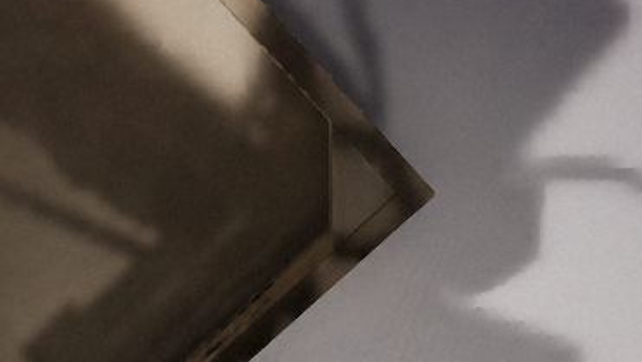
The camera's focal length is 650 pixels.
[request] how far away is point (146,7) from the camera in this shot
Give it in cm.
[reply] Looks like 24.1 centimetres.
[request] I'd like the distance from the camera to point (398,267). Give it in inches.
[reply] Somewhere near 10.1 inches.
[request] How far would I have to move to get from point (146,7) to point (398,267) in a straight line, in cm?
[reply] roughly 13.7 centimetres
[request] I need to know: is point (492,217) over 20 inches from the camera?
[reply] no
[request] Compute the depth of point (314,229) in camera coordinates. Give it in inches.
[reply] I'd say 9.8 inches.
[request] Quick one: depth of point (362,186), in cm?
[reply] It's 20.0 centimetres away.
